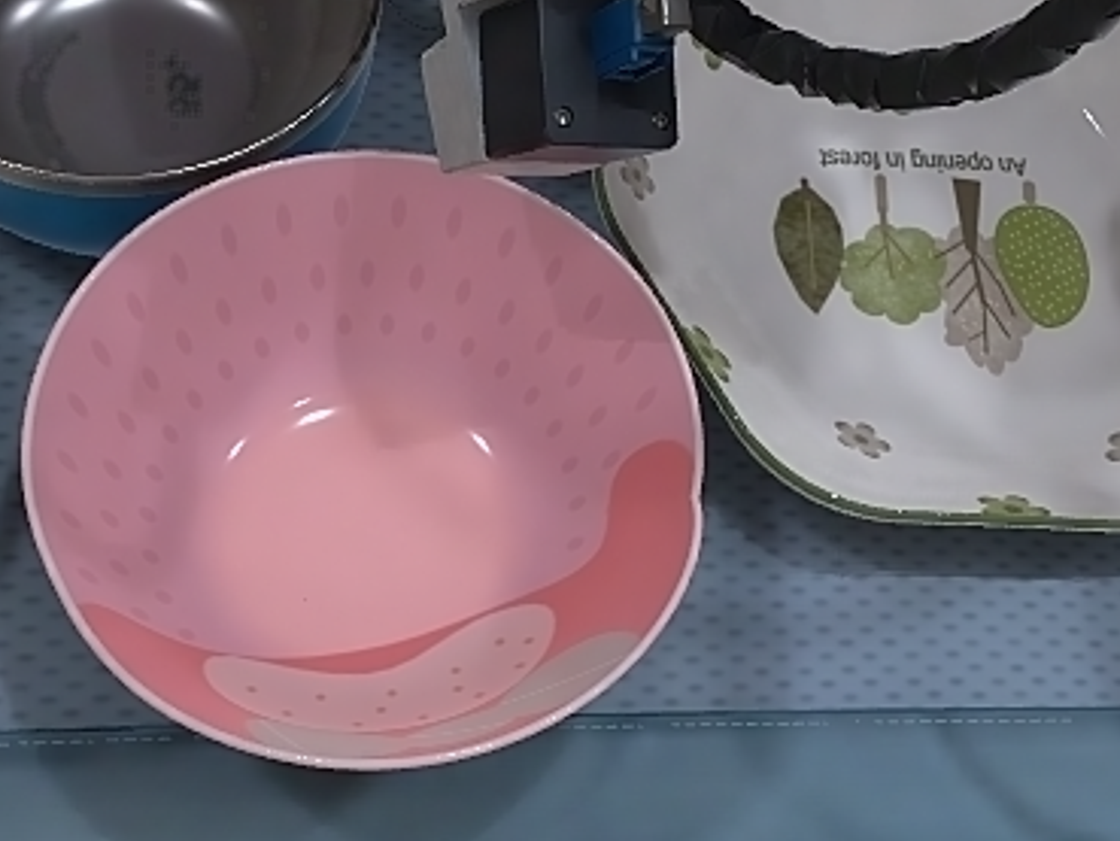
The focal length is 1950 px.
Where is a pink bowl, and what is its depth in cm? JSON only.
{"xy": [496, 426], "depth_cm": 46.4}
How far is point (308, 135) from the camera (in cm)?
44.3
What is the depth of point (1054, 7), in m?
0.286
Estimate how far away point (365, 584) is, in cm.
44.2
